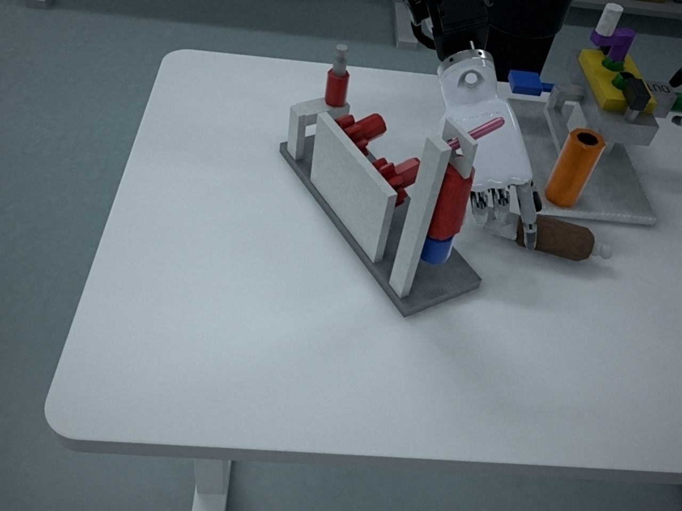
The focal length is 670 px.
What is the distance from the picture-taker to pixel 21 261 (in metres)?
1.57

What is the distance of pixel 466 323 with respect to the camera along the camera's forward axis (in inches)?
24.94

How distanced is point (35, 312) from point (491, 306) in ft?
3.81

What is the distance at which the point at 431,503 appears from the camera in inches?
50.56

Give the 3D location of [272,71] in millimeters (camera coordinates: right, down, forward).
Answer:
(-91, -244, 887)

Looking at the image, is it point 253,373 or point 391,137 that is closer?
point 253,373

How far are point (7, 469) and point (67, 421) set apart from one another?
0.86m

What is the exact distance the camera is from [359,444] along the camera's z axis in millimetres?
536

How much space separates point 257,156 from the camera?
2.509 ft

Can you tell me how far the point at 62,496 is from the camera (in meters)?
1.21

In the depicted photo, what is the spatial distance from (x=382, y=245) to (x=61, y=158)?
1450 millimetres

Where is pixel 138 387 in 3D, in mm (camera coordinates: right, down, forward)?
(-165, 108, 547)

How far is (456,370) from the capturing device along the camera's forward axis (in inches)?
23.44

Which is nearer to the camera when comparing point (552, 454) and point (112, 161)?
point (552, 454)

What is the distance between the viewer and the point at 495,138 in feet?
2.08

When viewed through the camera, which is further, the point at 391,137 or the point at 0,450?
the point at 0,450

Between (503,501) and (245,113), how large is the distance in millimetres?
920

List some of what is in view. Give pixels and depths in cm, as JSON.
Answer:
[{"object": "grey base fixture", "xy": [585, 151], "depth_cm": 69.2}, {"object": "rack", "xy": [352, 212], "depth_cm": 66.0}, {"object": "crank", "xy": [605, 38], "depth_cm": 74.5}]
